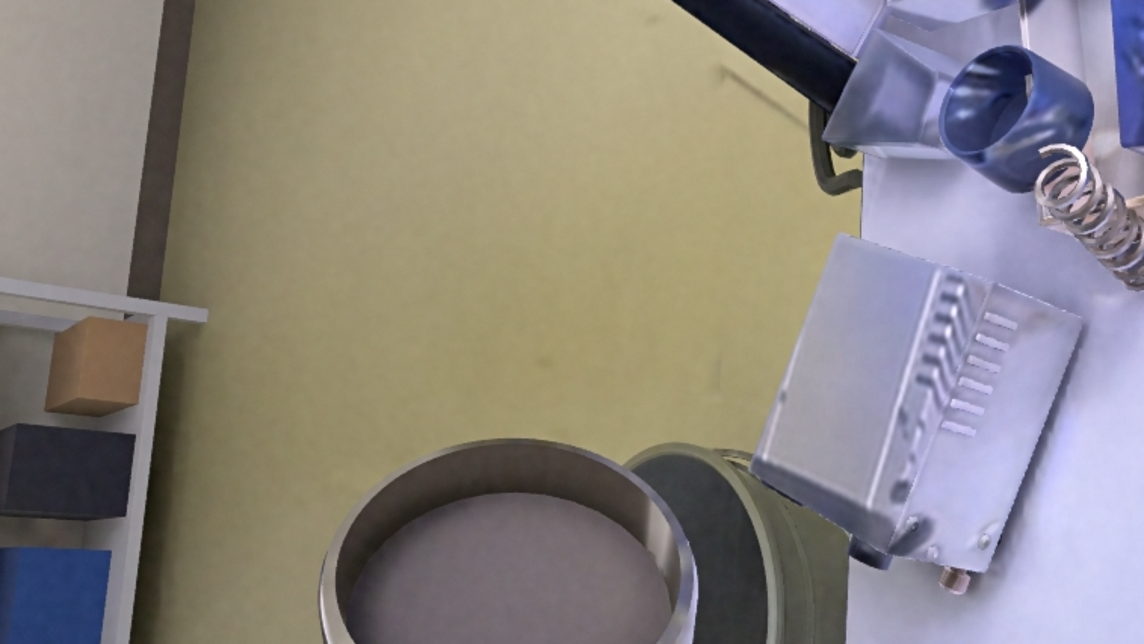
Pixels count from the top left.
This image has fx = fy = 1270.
Can the hand, opened 1 inch, get around the light grey metal box at (895,401)? Return JSON.
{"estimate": false}
